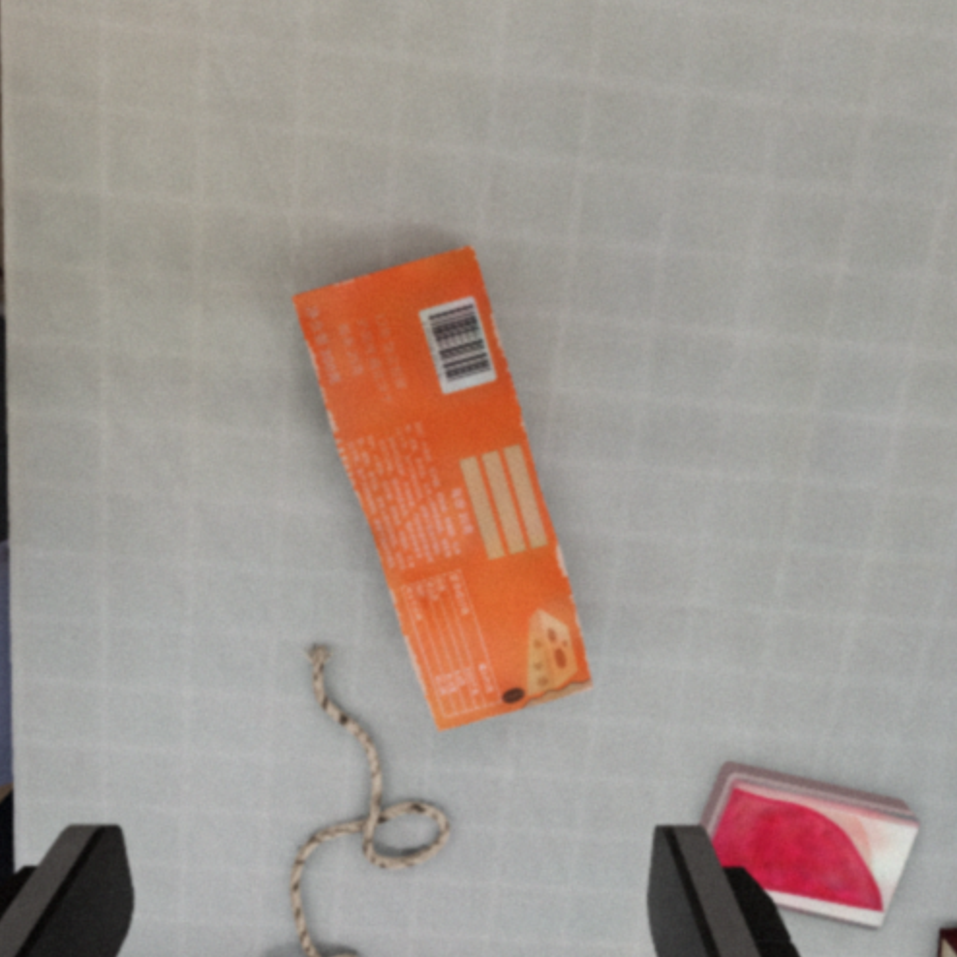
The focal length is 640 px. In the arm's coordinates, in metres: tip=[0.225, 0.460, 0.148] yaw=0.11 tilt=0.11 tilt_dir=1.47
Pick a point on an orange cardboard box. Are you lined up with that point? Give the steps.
Orange cardboard box: at (465, 622)
Going straight down, the gripper lands at: (426, 510)
Error right in the picture ≈ 0.019 m
Error up in the picture ≈ -0.057 m
Picture right, in the arm's axes = (cos(yaw), sin(yaw)) = (cos(0.11), sin(0.11)) = (0.994, 0.110)
Picture up, in the arm's axes = (-sin(yaw), cos(yaw)) = (-0.110, 0.994)
Move = error right × picture right + error up × picture up = 0.019 × (0.994, 0.110) + (-0.057) × (-0.110, 0.994) = (0.025, -0.055) m
Goal = tip + move = (0.225, 0.460) + (0.025, -0.055) = (0.250, 0.405) m
Distance to move = √(0.025² + (-0.055)²) = 0.060 m
Lined up (within 0.02 m)? 0.060 ≥ 0.02, so no
